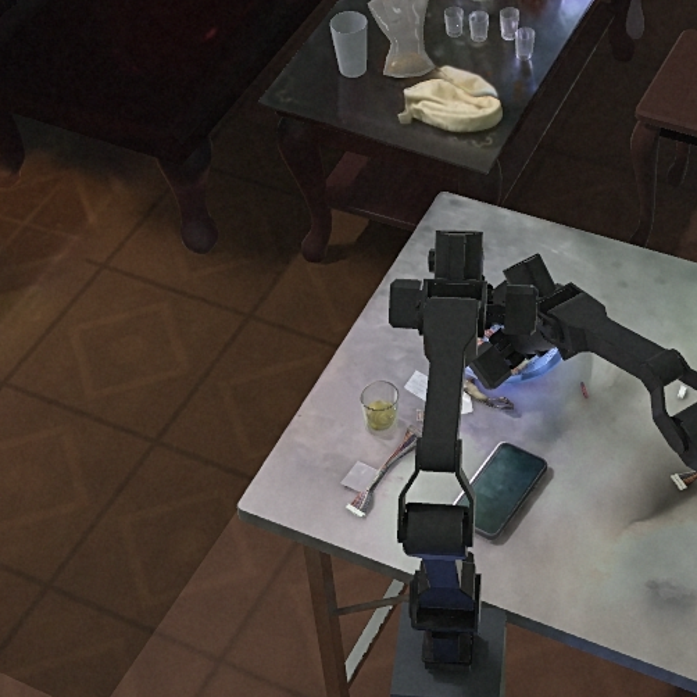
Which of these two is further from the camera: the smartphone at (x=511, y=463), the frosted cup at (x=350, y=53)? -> The frosted cup
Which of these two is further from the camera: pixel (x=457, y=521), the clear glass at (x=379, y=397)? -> The clear glass at (x=379, y=397)
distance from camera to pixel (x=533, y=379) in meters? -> 2.32 metres
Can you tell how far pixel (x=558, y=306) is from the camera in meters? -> 2.07 metres
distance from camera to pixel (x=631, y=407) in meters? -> 2.28 metres
